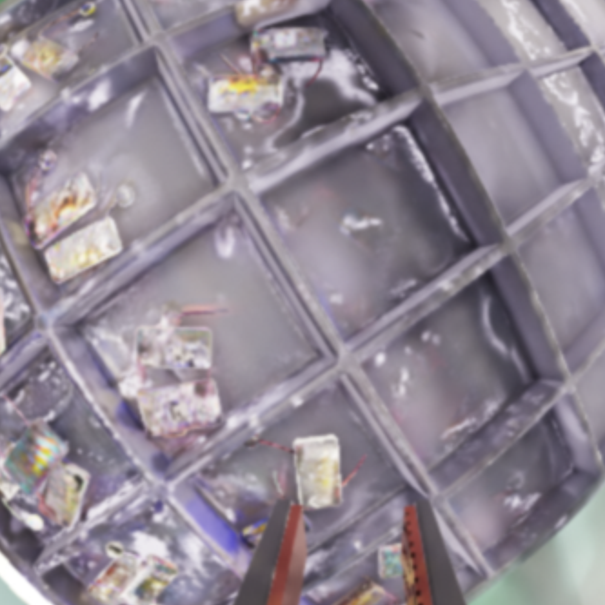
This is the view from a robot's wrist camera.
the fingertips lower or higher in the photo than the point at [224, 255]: Lower.
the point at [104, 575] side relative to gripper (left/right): Left.
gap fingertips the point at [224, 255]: 10.4 cm.
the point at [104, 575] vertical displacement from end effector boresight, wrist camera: Down 5.0 cm.
